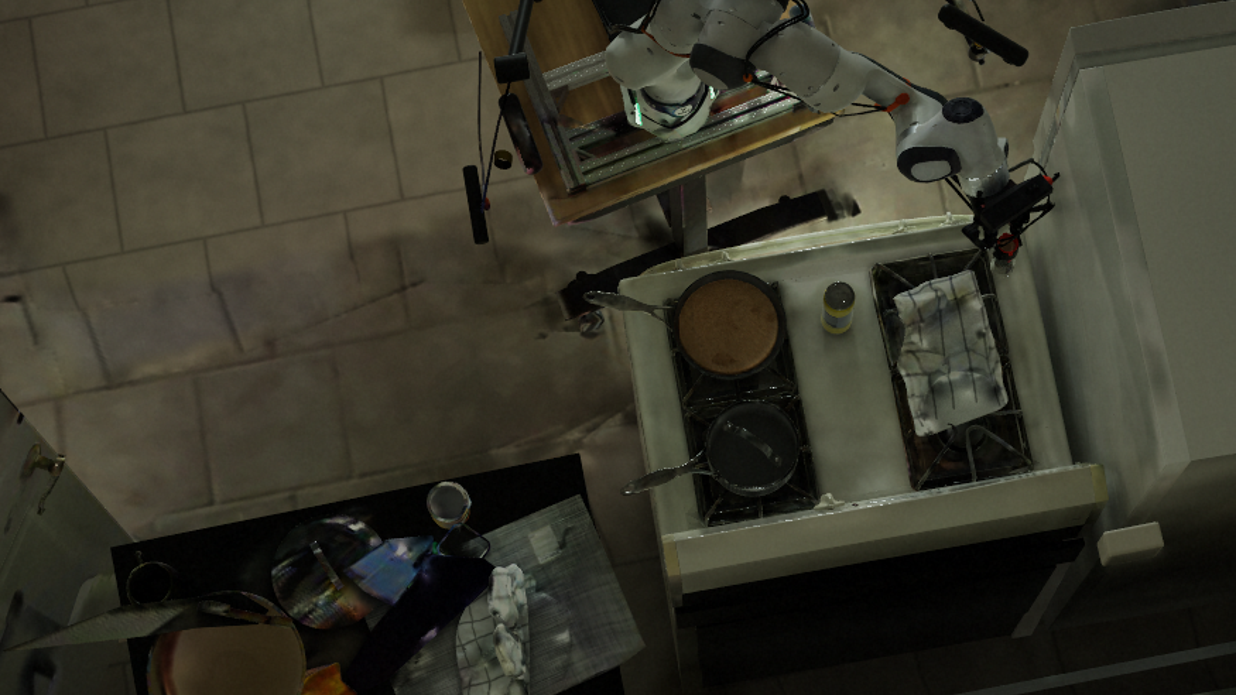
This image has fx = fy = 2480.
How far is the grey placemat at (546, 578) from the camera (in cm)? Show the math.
Real size ≈ 33.1 cm
Opposite edges: (521, 518), (590, 679)
Size in the image = √((590 - 521)² + (679 - 518)²) = 175 px
Depth = focal length × real size / size in the image = 2480 × 33.1 / 175 = 469.1 cm
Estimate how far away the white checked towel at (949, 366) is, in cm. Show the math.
Real size ≈ 26.9 cm
Opposite edges: (925, 282), (965, 422)
Size in the image = √((965 - 925)² + (422 - 282)²) = 146 px
Depth = focal length × real size / size in the image = 2480 × 26.9 / 146 = 456.9 cm
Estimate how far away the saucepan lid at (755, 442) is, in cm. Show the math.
Real size ≈ 16.4 cm
Opposite edges: (720, 478), (785, 413)
Size in the image = √((785 - 720)² + (478 - 413)²) = 92 px
Depth = focal length × real size / size in the image = 2480 × 16.4 / 92 = 442.1 cm
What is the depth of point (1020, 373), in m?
4.555
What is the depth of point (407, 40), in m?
5.705
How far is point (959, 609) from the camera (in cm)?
490.0
